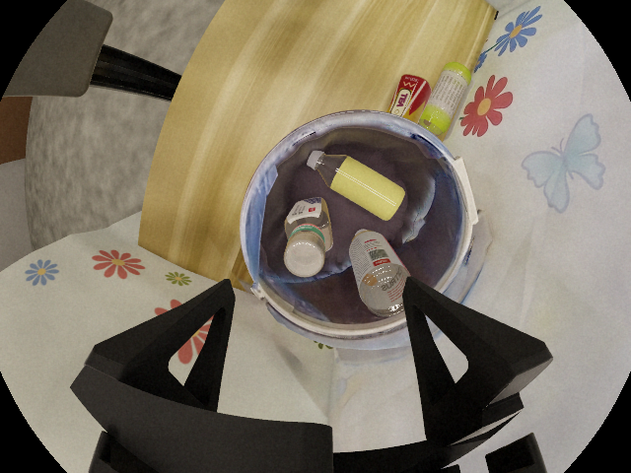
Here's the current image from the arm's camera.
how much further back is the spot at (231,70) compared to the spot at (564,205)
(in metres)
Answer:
0.255 meters.
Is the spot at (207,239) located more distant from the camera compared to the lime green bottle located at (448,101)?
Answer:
Yep.
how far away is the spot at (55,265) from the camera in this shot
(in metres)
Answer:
0.272 meters.
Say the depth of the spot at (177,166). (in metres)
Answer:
0.465 meters.
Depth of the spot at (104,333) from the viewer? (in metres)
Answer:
0.250 meters.
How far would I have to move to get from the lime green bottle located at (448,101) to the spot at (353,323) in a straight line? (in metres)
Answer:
0.430 meters.
